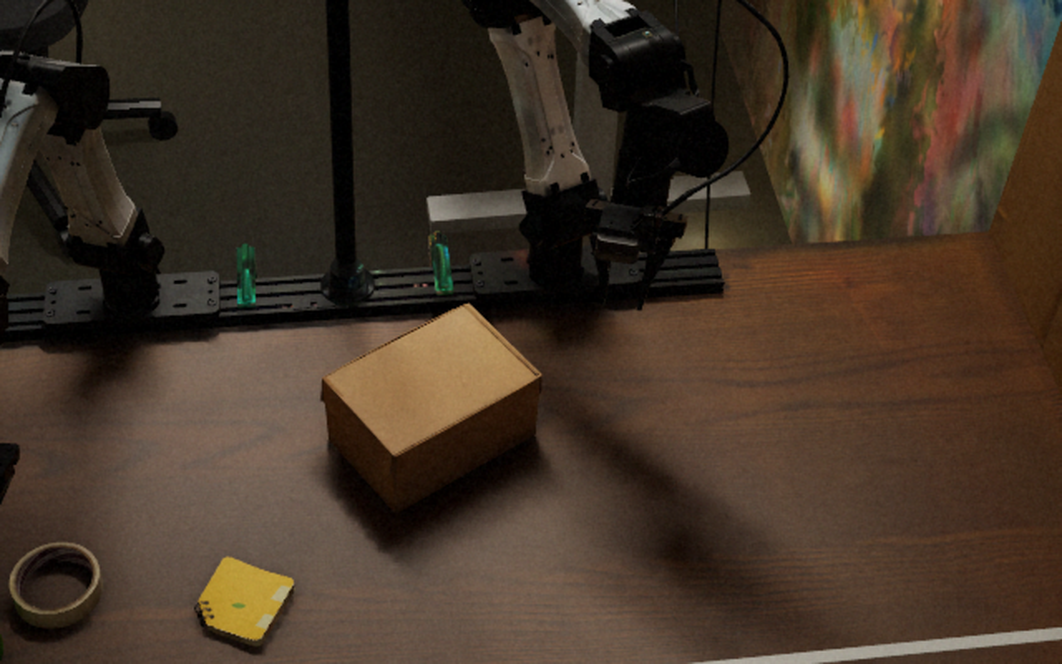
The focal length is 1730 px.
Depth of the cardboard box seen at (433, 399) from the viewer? about 1.83 metres
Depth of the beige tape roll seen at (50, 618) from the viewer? about 1.72 metres
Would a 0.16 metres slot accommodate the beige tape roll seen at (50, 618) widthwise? yes
